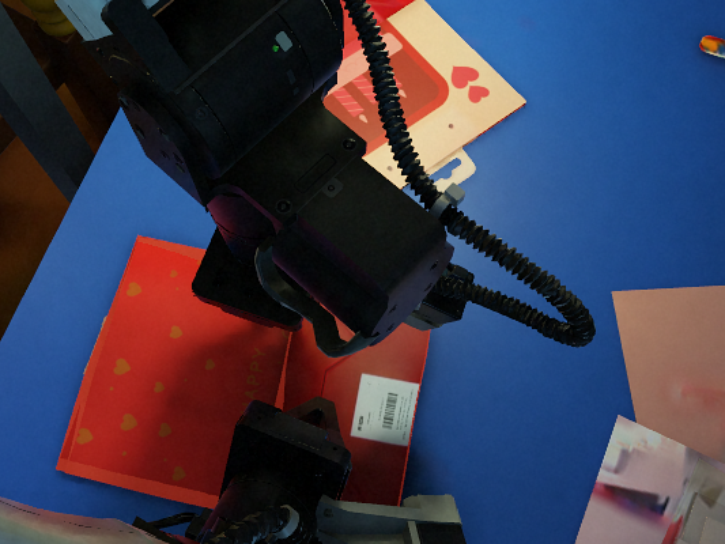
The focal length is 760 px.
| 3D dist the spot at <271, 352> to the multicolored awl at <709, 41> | 0.45 metres |
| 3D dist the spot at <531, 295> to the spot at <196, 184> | 0.35 metres |
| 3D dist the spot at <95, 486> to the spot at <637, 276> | 0.42 metres |
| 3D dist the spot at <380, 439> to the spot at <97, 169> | 0.31 metres |
